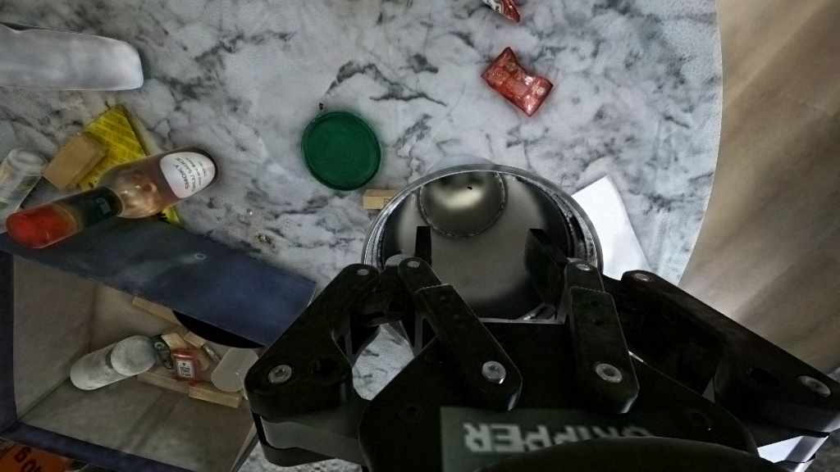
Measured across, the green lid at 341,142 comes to 8.9 centimeters.
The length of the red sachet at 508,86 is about 6.4 centimeters.
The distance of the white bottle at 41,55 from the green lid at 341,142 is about 22.4 centimeters.
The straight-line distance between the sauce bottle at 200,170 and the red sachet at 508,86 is 32.3 centimeters.
